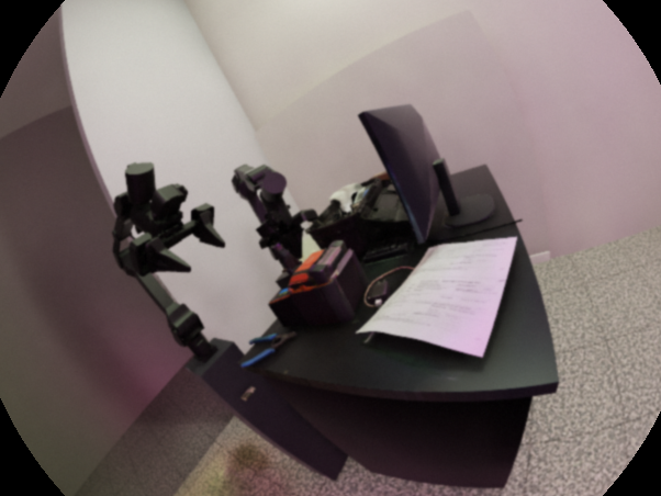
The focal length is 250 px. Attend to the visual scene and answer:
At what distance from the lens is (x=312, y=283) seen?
48.2cm

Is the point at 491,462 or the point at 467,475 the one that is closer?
the point at 491,462

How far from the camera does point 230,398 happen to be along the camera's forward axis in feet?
1.87

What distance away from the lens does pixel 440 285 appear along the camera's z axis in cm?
38.5

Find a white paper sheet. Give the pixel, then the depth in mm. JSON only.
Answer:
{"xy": [462, 293], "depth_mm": 341}

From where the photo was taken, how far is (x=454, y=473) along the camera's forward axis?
0.44 meters

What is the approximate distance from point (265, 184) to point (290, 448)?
0.83 meters

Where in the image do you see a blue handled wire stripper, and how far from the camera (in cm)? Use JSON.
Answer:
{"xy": [289, 336], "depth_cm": 52.0}

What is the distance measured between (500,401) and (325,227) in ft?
1.94

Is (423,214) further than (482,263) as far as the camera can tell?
Yes

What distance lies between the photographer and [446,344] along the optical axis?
0.28m

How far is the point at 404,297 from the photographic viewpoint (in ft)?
1.35

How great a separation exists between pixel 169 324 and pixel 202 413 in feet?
5.36

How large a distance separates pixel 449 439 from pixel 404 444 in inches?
5.20

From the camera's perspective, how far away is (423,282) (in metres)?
0.42

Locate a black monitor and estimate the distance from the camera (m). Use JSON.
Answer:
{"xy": [424, 167], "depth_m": 0.549}

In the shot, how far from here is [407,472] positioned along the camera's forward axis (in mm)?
562

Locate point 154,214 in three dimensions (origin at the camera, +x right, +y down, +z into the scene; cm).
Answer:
(-29.1, -5.5, 34.3)

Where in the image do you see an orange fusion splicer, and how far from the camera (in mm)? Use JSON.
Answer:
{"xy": [331, 268], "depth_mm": 488}

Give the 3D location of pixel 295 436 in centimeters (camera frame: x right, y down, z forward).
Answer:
(-12.1, 64.5, 69.2)
